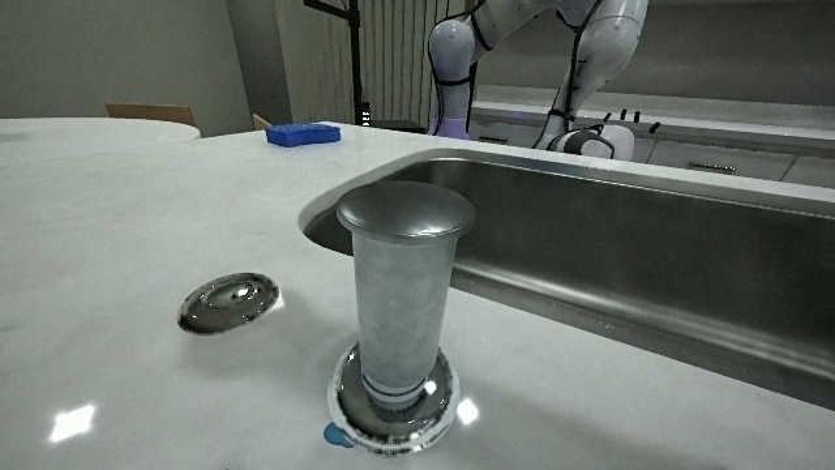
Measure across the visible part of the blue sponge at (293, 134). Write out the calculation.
True span ≈ 12.5 cm
Edge pixels: (266, 136), (340, 133)
Span in pixels = √((340 − 266)² + (136 − 133)²) = 74 px
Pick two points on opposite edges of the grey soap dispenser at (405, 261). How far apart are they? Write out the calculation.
True span ≈ 6.7 cm
Edge pixels: (405, 181), (405, 387)
Span in pixels = 387 − 181 = 206 px
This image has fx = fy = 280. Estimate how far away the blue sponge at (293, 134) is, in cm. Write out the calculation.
Distance = focal length × true span ÷ span in pixels = 280 × 12.5 ÷ 74 = 47.3 cm
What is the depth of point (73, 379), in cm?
10.9
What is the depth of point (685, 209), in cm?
43.2
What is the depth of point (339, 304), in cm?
15.3
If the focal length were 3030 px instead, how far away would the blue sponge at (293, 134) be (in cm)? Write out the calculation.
Distance = focal length × true span ÷ span in pixels = 3030 × 12.5 ÷ 74 = 511.8 cm
